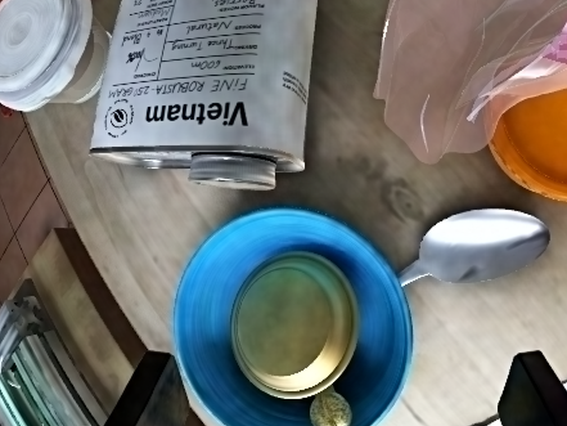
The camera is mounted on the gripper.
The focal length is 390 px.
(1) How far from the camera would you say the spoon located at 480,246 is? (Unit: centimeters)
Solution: 17.9 centimeters
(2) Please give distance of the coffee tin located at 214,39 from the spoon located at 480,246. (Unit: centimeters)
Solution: 16.3 centimeters
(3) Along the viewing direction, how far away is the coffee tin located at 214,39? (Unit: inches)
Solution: 6.6 inches
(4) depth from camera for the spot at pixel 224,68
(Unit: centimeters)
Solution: 16.5 centimeters
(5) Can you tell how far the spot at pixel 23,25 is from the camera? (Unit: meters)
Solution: 0.199 meters
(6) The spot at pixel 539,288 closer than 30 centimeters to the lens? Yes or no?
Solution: yes
